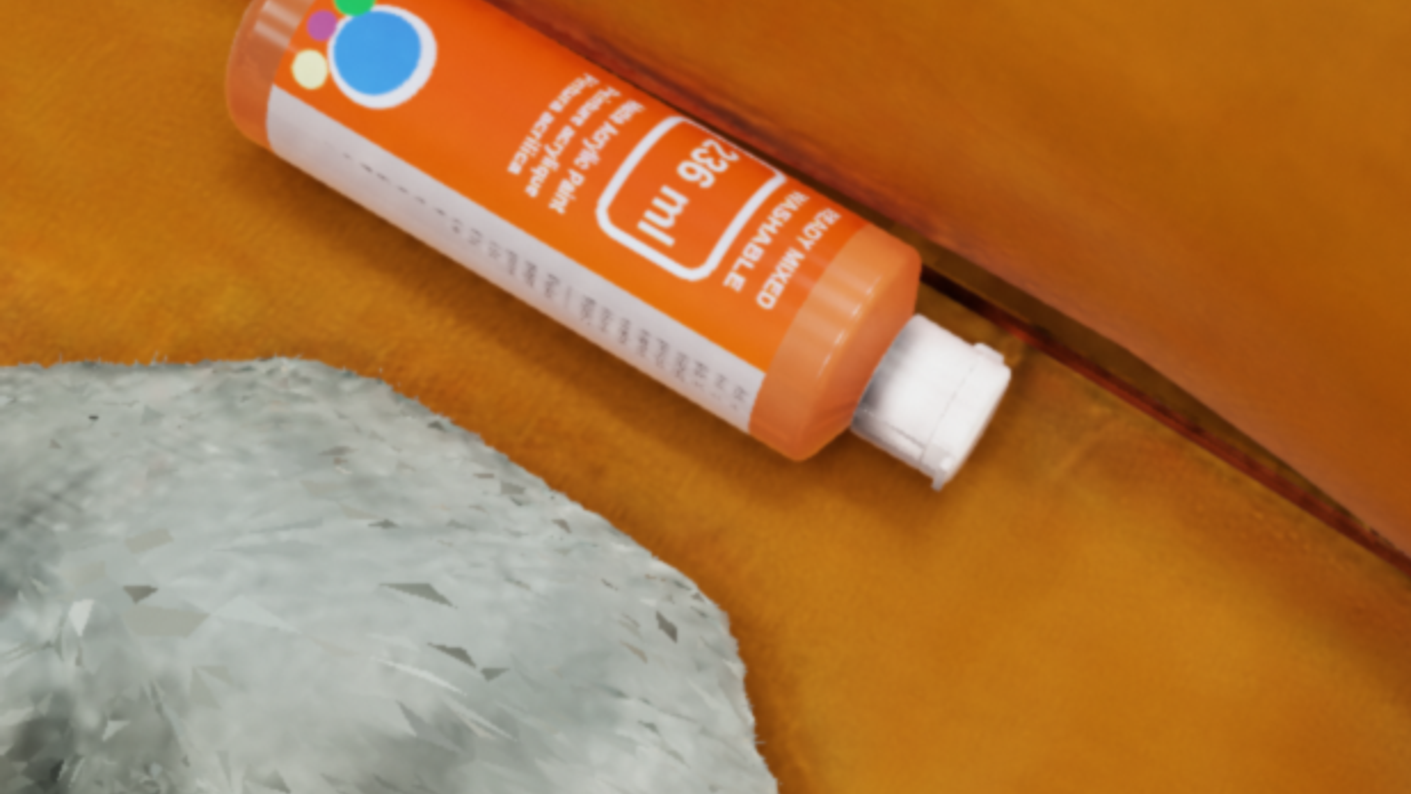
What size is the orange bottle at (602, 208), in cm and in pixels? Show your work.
Physical size: about 14.1 cm
Opposite edges: (250, 4), (875, 366)
Size in the image = sqrt((875 - 250)^2 + (366 - 4)^2) = 722 px
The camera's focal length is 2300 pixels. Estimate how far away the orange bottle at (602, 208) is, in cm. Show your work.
Distance = focal length * physical size / size in the image = 2300 * 14.1 / 722 = 44.9 cm
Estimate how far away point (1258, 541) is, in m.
0.489
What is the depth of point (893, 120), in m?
0.431
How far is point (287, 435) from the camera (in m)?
0.413
